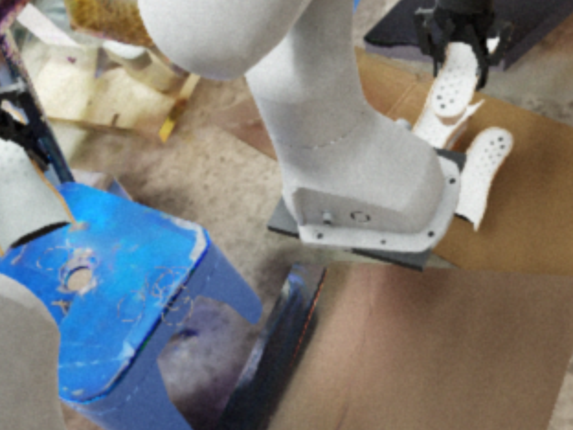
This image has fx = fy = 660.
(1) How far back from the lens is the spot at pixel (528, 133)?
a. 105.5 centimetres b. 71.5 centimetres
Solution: a
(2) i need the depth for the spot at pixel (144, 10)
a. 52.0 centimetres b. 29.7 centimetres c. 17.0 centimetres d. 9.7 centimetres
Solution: a
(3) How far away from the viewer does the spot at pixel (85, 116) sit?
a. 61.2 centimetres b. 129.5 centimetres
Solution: b
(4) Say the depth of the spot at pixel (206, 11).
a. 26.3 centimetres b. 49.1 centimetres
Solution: b
